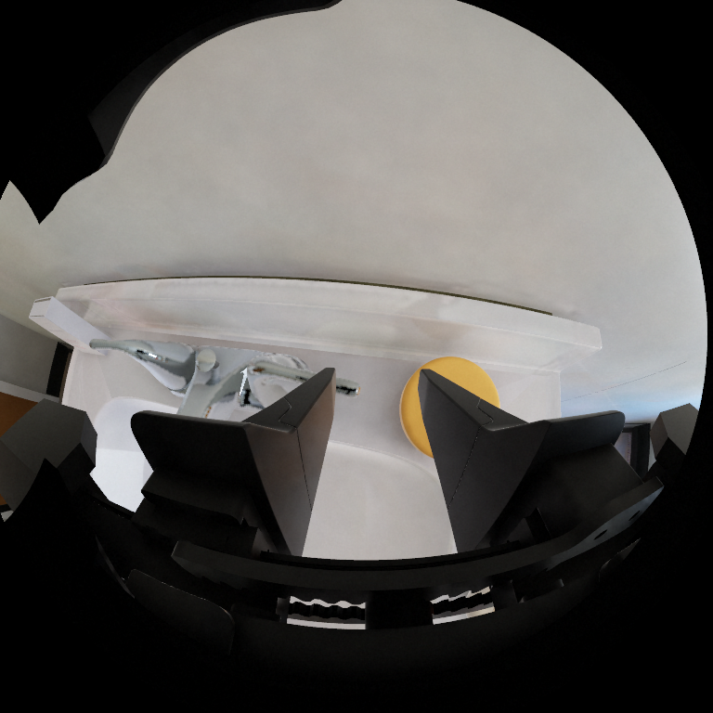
Query: Is the tap lever at (x=161, y=355) less than 7 centimetres away from the gripper tips or not?
Result: No
Query: How should I move — left/right, up/down — so the gripper aims at the white box at (x=72, y=325)? A rough figure will do.
Result: 32 centimetres left, 1 centimetre up
Query: Which way should I jog the tool to line it up with point (x=343, y=186), left or right?
Result: Left
